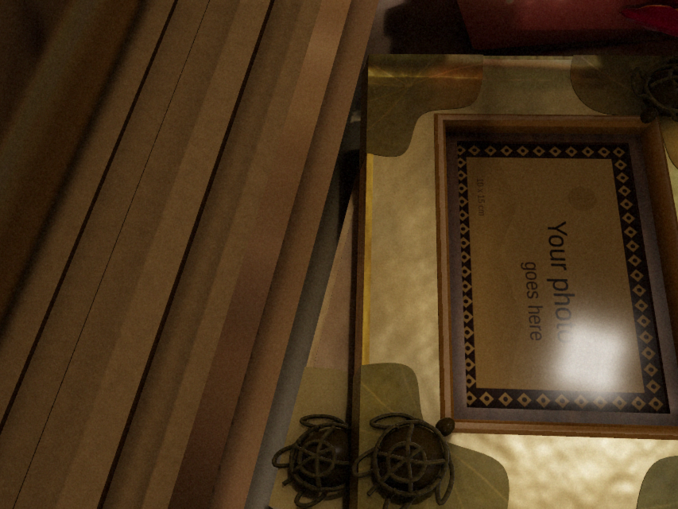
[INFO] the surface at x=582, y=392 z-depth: 35.3 cm
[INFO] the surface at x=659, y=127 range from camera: 40.2 cm
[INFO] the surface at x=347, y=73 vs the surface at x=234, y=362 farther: the surface at x=347, y=73
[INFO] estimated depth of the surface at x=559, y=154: 41.0 cm
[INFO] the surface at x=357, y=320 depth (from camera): 37.8 cm
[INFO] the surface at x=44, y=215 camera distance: 23.3 cm
